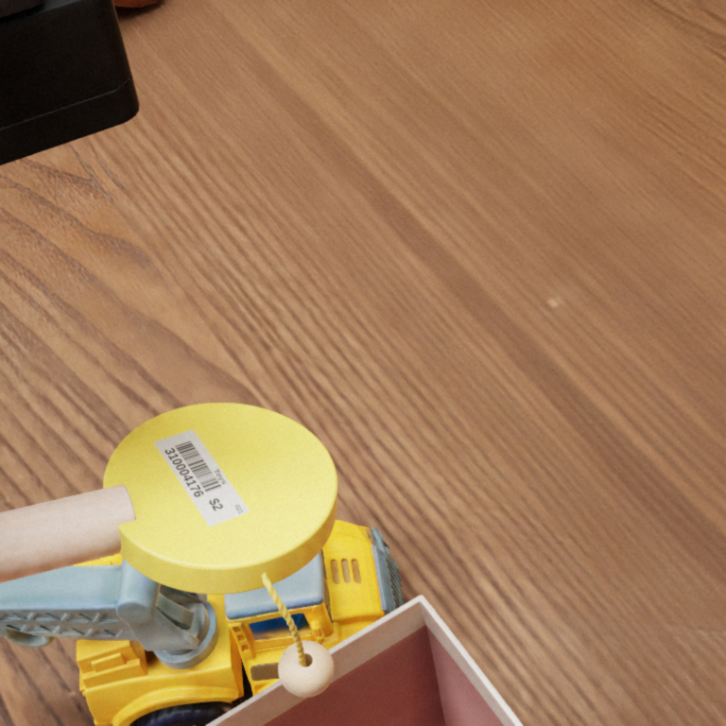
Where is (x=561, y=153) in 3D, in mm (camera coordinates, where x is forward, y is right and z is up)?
(683, 76, 80)

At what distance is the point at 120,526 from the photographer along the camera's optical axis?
358 mm

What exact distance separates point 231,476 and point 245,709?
10.5 centimetres

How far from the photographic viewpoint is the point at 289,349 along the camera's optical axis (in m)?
0.64

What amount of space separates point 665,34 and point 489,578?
0.847ft

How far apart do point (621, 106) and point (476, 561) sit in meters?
0.21

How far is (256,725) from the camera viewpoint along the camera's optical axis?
46.2 cm

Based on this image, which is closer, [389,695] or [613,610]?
[389,695]

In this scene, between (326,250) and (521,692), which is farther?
(326,250)

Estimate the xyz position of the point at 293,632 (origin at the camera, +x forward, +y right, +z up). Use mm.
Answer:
(363, -14, -55)

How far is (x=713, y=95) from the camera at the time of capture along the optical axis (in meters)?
0.69

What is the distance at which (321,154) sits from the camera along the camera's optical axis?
0.70 meters

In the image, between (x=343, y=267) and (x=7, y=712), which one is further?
(x=343, y=267)

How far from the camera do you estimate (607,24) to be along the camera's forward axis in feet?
2.37

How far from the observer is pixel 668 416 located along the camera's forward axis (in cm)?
60.2

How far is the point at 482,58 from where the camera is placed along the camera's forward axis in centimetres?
72.0

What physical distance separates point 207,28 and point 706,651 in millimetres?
353
